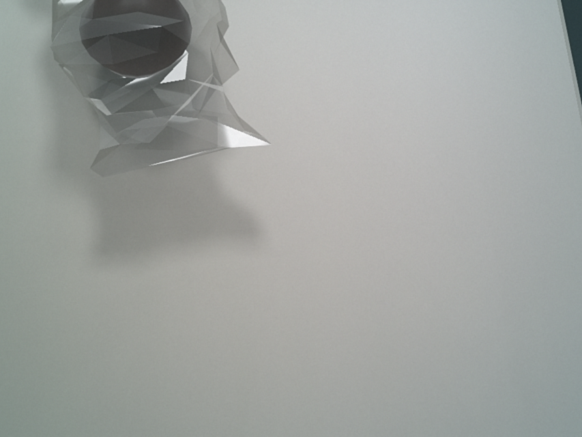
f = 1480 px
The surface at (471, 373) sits 31 centimetres from the camera.
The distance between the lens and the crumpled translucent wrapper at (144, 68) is 31 centimetres.
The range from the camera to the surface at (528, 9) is 36 centimetres.
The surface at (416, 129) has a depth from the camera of 34 centimetres.
